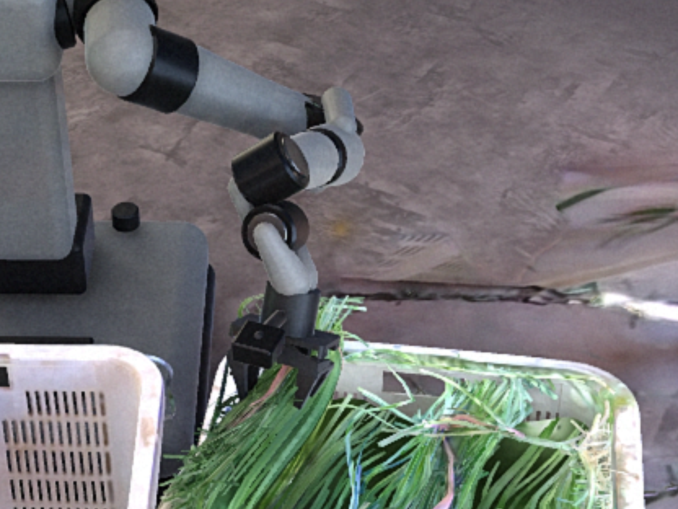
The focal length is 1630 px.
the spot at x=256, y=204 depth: 1.6m.
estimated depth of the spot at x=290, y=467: 1.9m.
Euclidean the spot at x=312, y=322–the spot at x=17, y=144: 0.5m.
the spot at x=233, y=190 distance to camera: 1.6m.
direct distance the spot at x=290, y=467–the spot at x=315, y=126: 0.4m.
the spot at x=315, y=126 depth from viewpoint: 1.8m.
